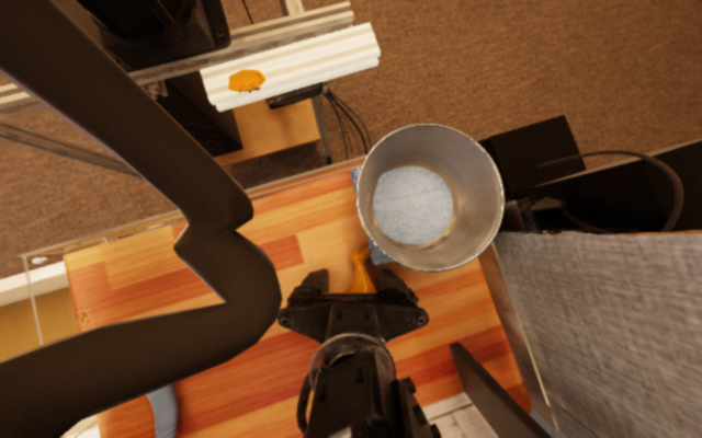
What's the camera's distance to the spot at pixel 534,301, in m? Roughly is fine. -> Around 0.21 metres
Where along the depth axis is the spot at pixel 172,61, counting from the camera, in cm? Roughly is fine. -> Around 23 centimetres
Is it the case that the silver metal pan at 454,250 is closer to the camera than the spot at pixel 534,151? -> Yes
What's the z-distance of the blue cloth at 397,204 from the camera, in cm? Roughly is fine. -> Around 20 centimetres
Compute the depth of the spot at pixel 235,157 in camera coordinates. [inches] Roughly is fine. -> Around 22 inches
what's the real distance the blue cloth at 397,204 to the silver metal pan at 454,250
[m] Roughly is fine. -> Around 0.06 metres
